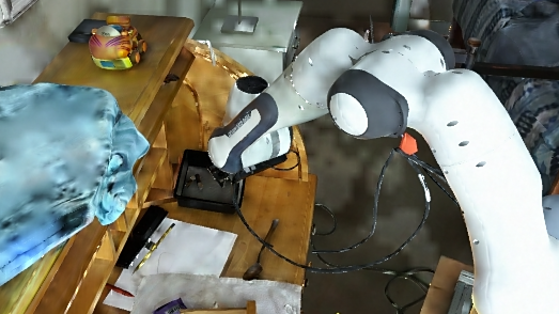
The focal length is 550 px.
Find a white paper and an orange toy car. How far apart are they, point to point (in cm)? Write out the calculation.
White paper: at (214, 251), depth ≈ 129.5 cm
Orange toy car: at (111, 42), depth ≈ 109.5 cm
Offset across the image ≈ 49.3 cm
Depth offset = 129.5 - 109.5 = 20.0 cm
Distance = √(offset across the image² + depth offset²) = √(49.3² + 20.0²) = 53.2 cm
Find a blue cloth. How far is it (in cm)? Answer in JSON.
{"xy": [56, 151], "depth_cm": 80.3}
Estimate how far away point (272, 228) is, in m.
1.349
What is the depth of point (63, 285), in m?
0.782
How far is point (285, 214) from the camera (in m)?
1.389
